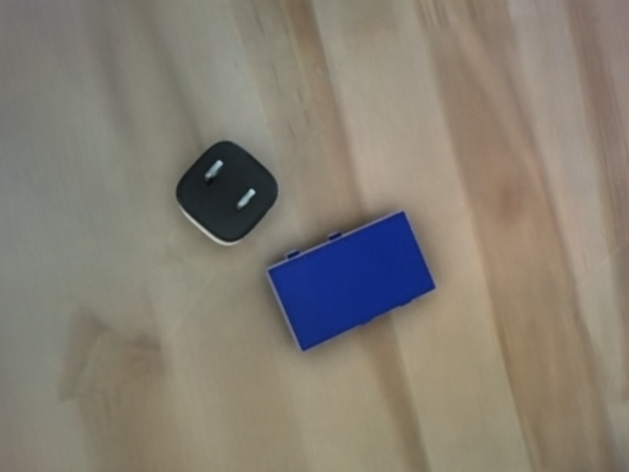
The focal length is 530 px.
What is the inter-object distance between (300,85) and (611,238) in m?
0.156

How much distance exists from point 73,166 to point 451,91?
15.7 centimetres

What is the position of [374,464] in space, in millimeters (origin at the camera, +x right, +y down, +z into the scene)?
(24, 93, 213)

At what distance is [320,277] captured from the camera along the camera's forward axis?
19.7 centimetres

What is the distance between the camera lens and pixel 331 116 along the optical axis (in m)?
0.216

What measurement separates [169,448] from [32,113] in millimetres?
135

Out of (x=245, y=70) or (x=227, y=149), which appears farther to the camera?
(x=245, y=70)

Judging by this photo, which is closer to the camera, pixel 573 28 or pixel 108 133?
pixel 108 133

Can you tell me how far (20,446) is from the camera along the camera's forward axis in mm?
188

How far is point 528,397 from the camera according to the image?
22.8 cm

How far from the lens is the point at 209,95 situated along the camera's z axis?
207 mm

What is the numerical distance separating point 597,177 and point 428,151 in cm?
8.2

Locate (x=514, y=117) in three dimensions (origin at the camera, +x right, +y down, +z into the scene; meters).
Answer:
(0.088, -0.052, 0.232)

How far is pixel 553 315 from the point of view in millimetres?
232

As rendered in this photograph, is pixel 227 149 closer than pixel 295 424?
Yes

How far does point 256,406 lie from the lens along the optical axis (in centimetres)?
20.5

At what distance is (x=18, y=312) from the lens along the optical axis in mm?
190
